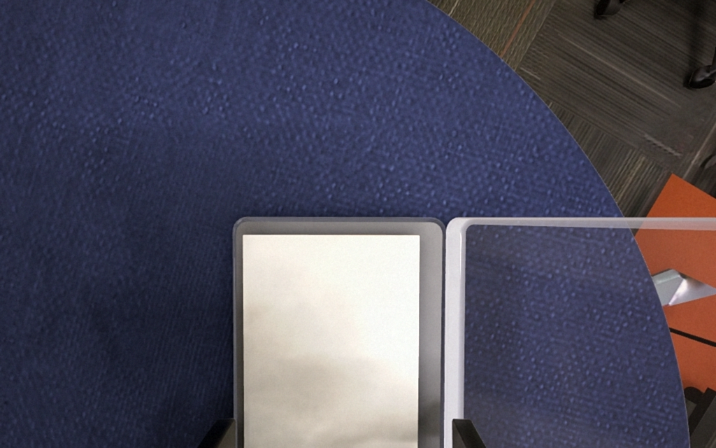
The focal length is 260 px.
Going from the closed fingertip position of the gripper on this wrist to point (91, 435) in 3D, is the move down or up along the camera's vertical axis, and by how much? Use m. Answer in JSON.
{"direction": "down", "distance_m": 0.023}

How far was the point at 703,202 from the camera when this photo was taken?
0.87 metres

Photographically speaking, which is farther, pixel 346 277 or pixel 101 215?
pixel 101 215

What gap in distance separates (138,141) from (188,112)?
0.03 metres

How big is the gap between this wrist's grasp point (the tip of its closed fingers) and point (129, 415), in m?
0.11

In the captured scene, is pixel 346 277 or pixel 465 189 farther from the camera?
pixel 465 189

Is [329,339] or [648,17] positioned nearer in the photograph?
[329,339]

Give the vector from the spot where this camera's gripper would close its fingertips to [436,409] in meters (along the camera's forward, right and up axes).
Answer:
(0.001, 0.041, 0.003)

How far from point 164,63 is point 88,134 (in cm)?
5.2

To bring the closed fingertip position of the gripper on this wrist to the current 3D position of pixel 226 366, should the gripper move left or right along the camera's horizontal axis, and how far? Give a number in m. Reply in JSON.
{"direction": "left", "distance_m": 0.062}

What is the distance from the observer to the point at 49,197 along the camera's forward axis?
134 mm

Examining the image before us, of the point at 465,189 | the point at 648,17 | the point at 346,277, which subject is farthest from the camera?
the point at 648,17

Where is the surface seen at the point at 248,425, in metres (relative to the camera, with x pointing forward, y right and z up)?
(0.114, -0.047, -0.087)

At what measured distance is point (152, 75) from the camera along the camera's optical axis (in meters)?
0.13

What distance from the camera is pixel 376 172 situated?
0.13 metres

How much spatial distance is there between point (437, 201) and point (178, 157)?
0.13 metres

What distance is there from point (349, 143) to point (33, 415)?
8.42 inches

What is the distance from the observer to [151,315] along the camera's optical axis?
0.442 feet

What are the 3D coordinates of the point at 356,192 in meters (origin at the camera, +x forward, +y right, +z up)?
(0.133, -0.001, 0.016)

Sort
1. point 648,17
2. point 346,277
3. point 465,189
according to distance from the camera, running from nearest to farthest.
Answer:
1. point 346,277
2. point 465,189
3. point 648,17

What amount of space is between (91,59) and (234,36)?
2.86 inches

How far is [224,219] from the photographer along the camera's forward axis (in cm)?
13.3

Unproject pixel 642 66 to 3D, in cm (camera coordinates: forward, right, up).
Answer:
(86.1, 92.3, 51.2)

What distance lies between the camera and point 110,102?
0.434ft

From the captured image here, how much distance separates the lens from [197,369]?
5.33 inches

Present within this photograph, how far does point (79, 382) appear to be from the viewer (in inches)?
5.35

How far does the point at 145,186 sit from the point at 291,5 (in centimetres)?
11.6
